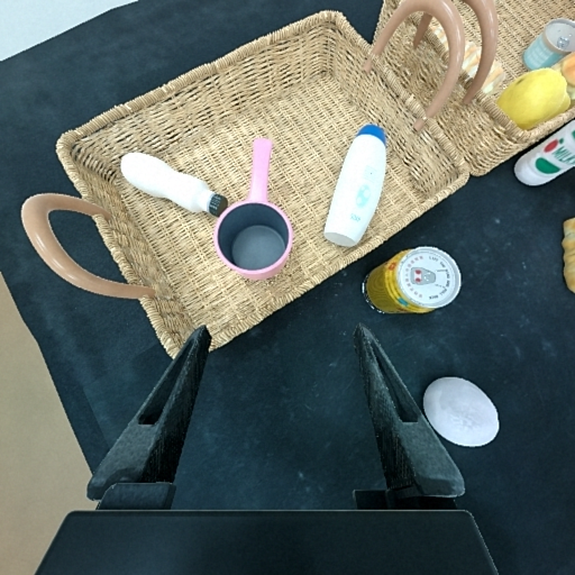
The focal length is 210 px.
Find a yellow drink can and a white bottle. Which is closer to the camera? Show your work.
Yellow drink can: pixel (405, 291), depth ≈ 19.0 cm
White bottle: pixel (352, 188), depth ≈ 24.5 cm
Depths: 19.0 < 24.5
Answer: yellow drink can
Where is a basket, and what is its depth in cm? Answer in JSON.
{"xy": [299, 135], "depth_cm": 30.3}
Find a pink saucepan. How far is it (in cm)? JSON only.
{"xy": [246, 245], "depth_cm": 27.0}
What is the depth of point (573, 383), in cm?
26.1
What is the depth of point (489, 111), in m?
0.249
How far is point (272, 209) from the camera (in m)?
0.229
